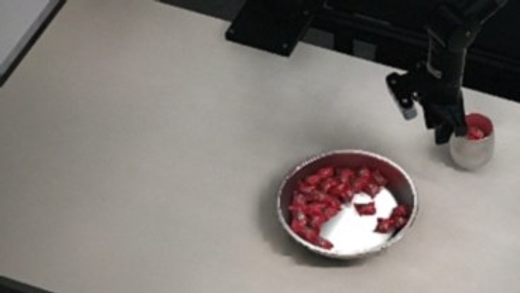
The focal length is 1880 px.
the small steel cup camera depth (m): 3.12
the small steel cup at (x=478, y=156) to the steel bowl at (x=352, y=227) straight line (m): 0.24
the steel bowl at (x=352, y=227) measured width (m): 0.23
